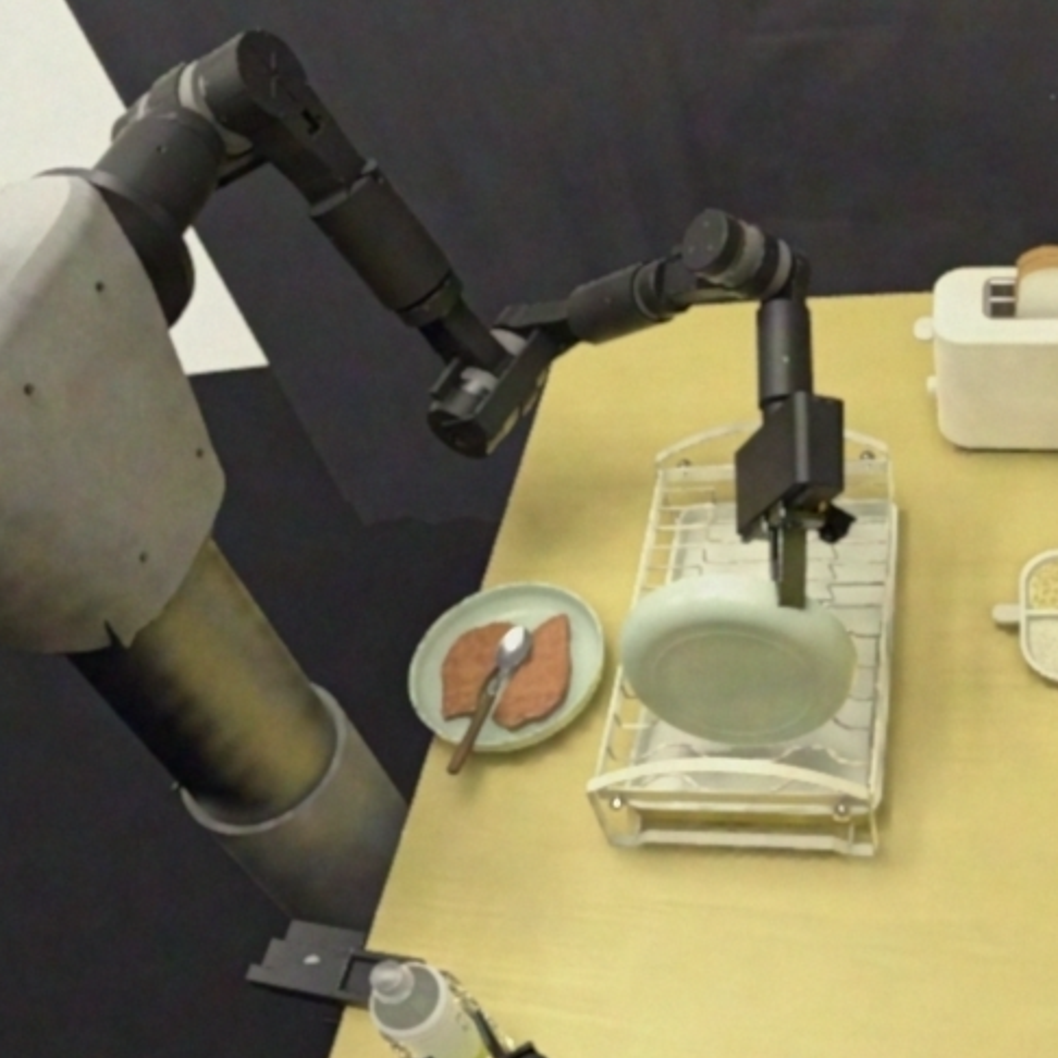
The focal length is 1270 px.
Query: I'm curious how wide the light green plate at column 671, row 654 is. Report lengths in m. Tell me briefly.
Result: Maybe 0.197 metres.
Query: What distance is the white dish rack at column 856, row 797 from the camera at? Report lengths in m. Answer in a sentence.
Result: Its depth is about 0.988 metres.
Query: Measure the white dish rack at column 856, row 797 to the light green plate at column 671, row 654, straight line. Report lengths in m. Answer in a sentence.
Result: They're about 0.193 metres apart.
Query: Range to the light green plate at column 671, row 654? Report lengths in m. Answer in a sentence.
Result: It's about 1.019 metres away.
